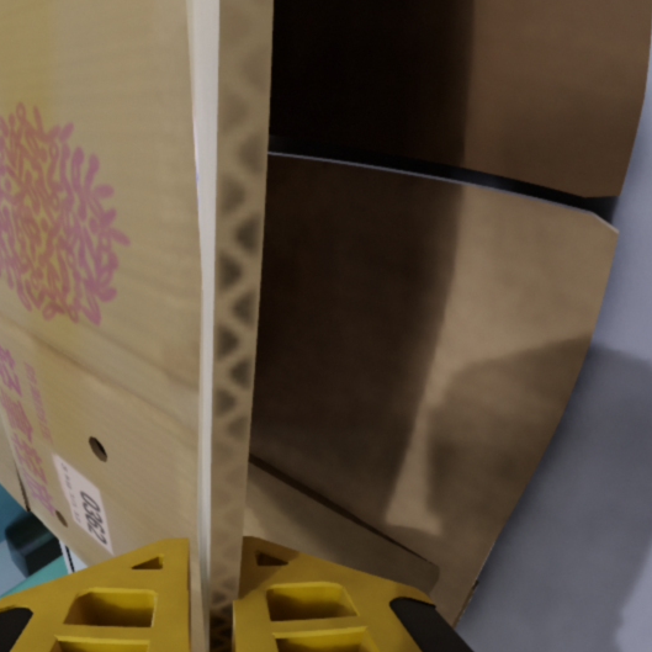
- For this image, is the point at (360, 547) less than 20cm away from the camera?
- yep
- How far back from the lens is the point at (392, 221)?
- ~11.4cm
- Quick one: the point at (125, 354) or the point at (130, 96), which is farther out from the camera?
- the point at (125, 354)
- Is the point at (364, 229) or is the point at (142, 589) the farther one from the camera?
- the point at (364, 229)
- Distance from the point at (125, 354) to the point at (78, 411)?
- ~6.4cm
